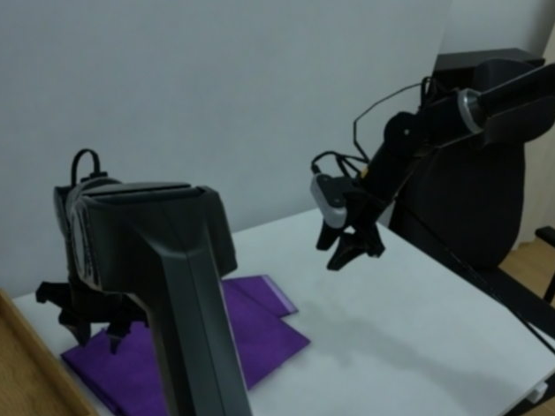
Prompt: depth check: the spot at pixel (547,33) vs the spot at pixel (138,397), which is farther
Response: The spot at pixel (547,33)

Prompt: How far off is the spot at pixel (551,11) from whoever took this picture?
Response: 2.10 m

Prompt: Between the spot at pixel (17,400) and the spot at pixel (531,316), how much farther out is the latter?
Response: 0.84 m

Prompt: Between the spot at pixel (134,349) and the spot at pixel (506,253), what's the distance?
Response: 1.25 m

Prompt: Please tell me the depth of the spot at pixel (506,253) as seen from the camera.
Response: 1.77 m

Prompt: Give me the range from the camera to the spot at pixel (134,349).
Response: 0.90 m

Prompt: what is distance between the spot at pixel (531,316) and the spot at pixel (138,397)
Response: 1.21 m

